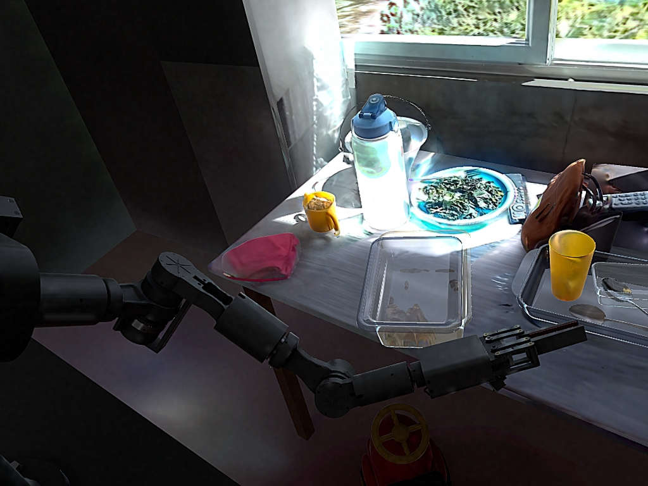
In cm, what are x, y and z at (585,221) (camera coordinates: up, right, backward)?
(4.0, 48.7, -102.1)

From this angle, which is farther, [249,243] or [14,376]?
[249,243]

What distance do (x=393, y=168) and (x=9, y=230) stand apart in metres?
0.771

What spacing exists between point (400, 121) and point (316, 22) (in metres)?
0.338

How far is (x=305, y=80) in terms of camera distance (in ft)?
5.007

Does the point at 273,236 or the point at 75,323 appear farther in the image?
the point at 273,236

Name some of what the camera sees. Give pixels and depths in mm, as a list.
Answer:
- small brown bag (558, 196): 1065 mm
- water bottle (385, 154): 1149 mm
- yellow plastic cup (569, 247): 995 mm
- clear plastic container (434, 282): 989 mm
- red toy (423, 461): 1345 mm

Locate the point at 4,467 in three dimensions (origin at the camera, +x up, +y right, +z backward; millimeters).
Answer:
(-108, -153, -262)

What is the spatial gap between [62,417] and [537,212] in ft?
3.298

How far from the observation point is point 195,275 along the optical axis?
2.856 ft

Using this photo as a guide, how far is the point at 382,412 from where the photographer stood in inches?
51.28

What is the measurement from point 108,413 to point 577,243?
88.5cm

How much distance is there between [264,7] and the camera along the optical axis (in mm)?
1411

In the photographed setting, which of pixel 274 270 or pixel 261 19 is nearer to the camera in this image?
pixel 274 270

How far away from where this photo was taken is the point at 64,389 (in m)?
0.350

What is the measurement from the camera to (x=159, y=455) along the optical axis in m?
0.298

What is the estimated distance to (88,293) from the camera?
0.756 m

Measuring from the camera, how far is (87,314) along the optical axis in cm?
75.6
